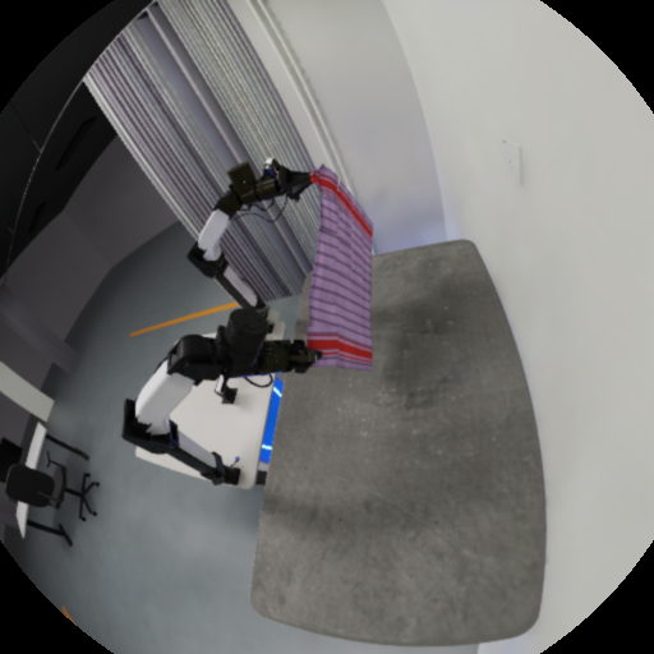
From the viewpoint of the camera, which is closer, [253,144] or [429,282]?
[429,282]

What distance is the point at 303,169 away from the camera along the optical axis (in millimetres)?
1443

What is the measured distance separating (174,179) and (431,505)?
2.201 meters

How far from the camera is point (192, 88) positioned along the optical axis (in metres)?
1.040

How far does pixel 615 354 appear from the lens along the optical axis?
0.704 ft

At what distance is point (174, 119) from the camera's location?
1130mm

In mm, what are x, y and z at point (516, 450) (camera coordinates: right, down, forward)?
(471, 306, 502)

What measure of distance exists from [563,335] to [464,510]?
0.447 metres

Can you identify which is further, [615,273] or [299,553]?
[299,553]

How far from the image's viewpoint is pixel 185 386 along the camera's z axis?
1.289ft

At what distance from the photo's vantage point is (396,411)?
0.702 m

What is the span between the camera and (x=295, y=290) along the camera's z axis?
7.594 ft

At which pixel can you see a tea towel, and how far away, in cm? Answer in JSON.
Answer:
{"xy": [341, 249], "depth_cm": 64.0}

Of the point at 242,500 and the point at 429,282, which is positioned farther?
the point at 242,500

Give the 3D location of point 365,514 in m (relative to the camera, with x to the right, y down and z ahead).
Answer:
(0.098, 0.470, 0.558)

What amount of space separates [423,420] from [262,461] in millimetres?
702

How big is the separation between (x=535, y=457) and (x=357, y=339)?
569mm

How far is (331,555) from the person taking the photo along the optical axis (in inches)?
20.14
